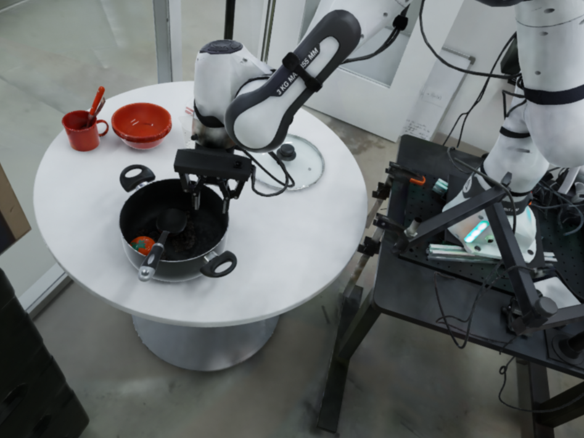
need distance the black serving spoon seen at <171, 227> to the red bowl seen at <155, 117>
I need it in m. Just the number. 0.40
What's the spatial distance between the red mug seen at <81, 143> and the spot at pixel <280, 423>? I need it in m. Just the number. 1.13
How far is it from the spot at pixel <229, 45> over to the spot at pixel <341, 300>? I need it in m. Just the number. 1.40
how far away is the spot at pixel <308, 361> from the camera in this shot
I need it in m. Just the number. 1.72
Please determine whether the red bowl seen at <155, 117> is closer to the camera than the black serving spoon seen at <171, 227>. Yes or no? no
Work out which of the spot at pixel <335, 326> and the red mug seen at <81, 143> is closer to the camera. red mug seen at <81, 143>
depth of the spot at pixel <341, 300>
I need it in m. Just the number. 1.92
